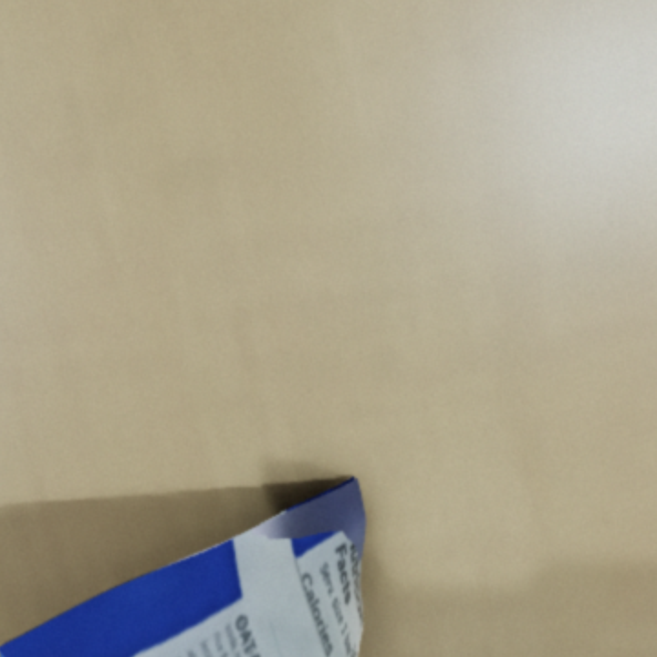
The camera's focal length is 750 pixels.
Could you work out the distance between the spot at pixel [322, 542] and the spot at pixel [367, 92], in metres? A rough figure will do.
The distance is about 0.08 metres.
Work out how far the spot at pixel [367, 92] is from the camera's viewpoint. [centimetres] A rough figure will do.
13 centimetres from the camera.
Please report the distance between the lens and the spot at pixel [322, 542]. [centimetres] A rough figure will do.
Roughly 14 centimetres from the viewpoint.
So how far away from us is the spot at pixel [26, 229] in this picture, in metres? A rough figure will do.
Roughly 0.13 metres.
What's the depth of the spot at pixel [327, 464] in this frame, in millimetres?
Around 148 millimetres.
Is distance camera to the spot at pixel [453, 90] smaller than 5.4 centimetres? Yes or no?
no
